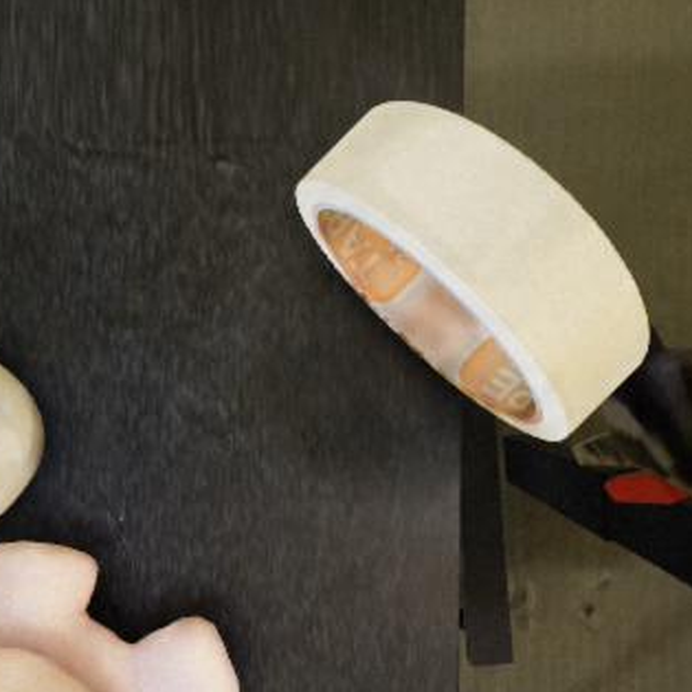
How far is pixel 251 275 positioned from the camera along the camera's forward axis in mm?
178

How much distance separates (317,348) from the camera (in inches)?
7.02

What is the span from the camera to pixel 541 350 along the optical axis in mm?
91

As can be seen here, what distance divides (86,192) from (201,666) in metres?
0.170

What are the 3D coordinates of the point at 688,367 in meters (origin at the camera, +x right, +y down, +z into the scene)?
(0.150, 0.011, 0.224)

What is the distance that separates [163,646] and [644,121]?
44.34 inches

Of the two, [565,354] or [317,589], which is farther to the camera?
[317,589]

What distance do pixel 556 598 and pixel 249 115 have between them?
3.346 ft

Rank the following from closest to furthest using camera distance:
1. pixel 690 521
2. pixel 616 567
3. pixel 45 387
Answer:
1. pixel 45 387
2. pixel 690 521
3. pixel 616 567

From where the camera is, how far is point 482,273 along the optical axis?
8.8cm

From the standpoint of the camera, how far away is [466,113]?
36.94 inches

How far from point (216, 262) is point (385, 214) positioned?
0.101m

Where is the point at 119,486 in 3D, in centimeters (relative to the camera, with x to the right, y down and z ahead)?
(-8.4, 5.2, 17.2)

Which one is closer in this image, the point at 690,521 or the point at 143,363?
the point at 143,363

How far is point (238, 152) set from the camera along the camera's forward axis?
179 mm

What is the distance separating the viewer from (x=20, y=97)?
0.574ft

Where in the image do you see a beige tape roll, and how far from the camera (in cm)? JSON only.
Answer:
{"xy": [541, 291], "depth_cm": 8.9}

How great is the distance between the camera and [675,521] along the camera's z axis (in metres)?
0.452
